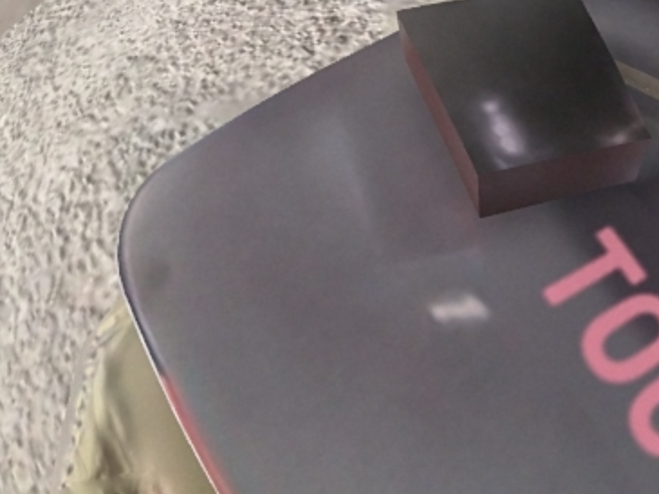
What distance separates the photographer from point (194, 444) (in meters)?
0.17

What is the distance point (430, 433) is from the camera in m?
0.15

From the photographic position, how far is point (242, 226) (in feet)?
0.66

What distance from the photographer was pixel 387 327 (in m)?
0.17

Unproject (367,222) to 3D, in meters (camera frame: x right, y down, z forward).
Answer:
(0.013, -0.008, 0.188)

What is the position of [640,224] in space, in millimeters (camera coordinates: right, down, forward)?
(103, -8, 163)

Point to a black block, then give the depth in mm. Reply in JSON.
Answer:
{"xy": [542, 98], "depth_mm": 160}

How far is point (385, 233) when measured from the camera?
18.5cm

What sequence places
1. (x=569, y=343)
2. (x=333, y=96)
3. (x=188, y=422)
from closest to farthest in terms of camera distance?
(x=569, y=343) → (x=188, y=422) → (x=333, y=96)

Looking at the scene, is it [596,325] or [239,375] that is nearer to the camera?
[596,325]

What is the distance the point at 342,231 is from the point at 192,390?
7.5cm

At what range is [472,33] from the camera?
7.02 inches

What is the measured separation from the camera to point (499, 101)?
0.16m

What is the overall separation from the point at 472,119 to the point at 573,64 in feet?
0.14

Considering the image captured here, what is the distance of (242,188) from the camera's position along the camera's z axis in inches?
8.18

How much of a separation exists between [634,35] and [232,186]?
0.597 ft

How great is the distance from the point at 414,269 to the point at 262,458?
78 mm

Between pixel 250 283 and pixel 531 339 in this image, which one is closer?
pixel 531 339
